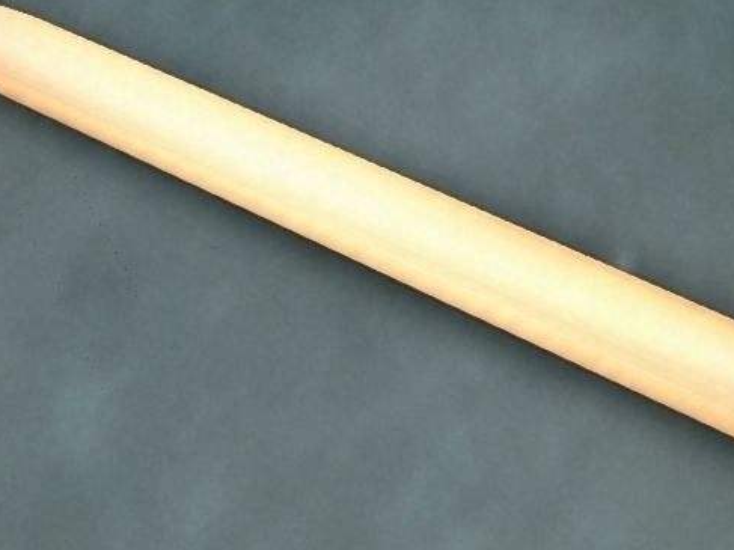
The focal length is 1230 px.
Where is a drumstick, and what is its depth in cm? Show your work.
Pixel: (584, 323)
Edges: (480, 317), (520, 227)
Apparent span = sqrt((520 - 480)^2 + (317 - 227)^2) = 98 px
Physical span ≈ 1.5 cm
Depth = focal length * physical span / apparent span = 1230 * 1.5 / 98 = 18.8 cm
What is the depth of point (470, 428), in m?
0.189
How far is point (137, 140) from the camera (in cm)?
20.4
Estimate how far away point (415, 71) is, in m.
0.209
